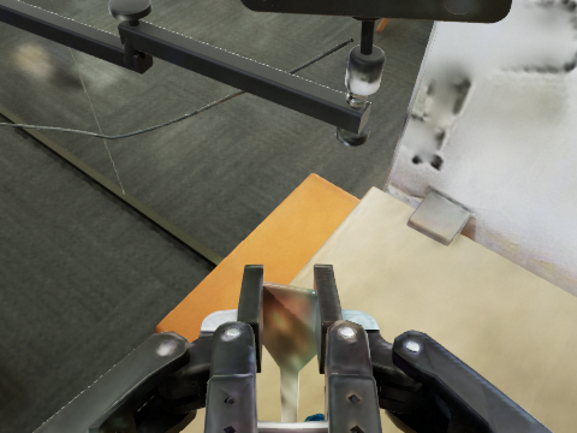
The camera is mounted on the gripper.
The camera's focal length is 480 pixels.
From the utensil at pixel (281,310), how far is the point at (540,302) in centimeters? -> 40.6
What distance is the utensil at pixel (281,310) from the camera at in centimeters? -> 17.5
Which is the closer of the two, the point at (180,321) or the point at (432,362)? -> point at (432,362)
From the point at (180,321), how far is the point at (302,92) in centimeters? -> 43.0
